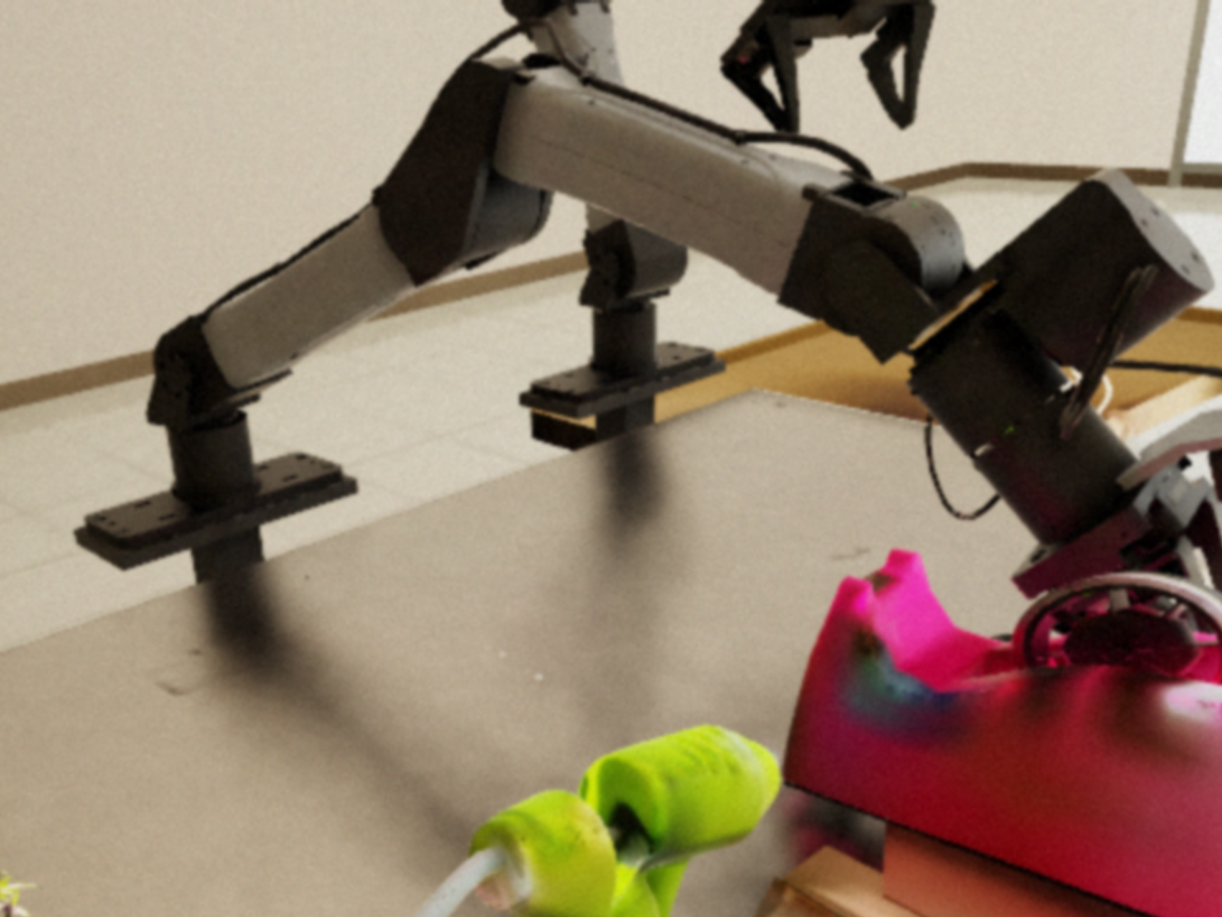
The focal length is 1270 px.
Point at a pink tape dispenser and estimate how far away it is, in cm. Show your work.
Location: (1164, 762)
Edges: (1009, 868), (1119, 573)
Apparent size = √((1119 - 1009)² + (868 - 573)²) = 315 px
True size ≈ 12.8 cm
Distance = focal length · true size / apparent size = 1270 · 12.8 / 315 = 51.6 cm
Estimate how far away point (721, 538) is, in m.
0.894
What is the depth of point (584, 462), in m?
1.063
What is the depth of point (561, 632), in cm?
77.8
